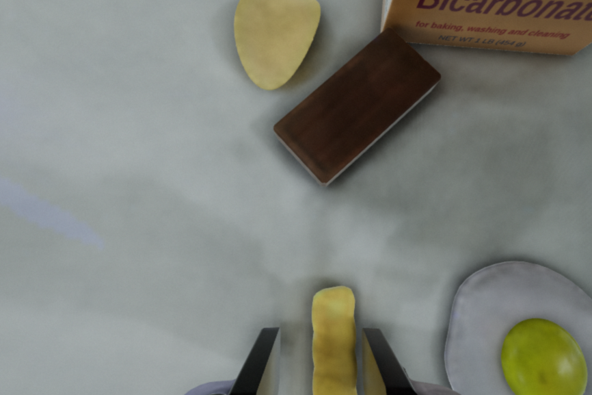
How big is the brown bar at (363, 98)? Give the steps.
True size ≈ 6.8 cm
Endpoints: (296, 159), (416, 51)
Apparent size = √((416 - 296)² + (159 - 51)²) = 161 px
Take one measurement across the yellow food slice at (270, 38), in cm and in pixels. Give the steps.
True size ≈ 3.3 cm
Endpoints: (233, 28), (308, 49)
Apparent size = √((308 - 233)² + (49 - 28)²) = 78 px
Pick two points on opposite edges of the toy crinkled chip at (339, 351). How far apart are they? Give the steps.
True size ≈ 1.6 cm
Endpoints: (312, 352), (355, 351)
Apparent size = √((355 - 312)² + (352 - 351)²) = 43 px
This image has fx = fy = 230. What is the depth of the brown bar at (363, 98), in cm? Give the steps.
Depth = focal length × true size / apparent size = 230 × 6.8 / 161 = 9.7 cm
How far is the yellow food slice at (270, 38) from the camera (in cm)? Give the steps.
Depth = focal length × true size / apparent size = 230 × 3.3 / 78 = 9.7 cm
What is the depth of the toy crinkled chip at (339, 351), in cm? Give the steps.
Depth = focal length × true size / apparent size = 230 × 1.6 / 43 = 8.6 cm
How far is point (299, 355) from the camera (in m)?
0.092
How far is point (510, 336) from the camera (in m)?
0.086
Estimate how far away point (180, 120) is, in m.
0.106
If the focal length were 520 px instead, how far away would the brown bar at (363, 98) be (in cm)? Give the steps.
Depth = focal length × true size / apparent size = 520 × 6.8 / 161 = 22.0 cm
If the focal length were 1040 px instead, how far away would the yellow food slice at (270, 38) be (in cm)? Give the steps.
Depth = focal length × true size / apparent size = 1040 × 3.3 / 78 = 44.0 cm
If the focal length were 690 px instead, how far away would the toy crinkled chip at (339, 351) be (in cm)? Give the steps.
Depth = focal length × true size / apparent size = 690 × 1.6 / 43 = 25.7 cm
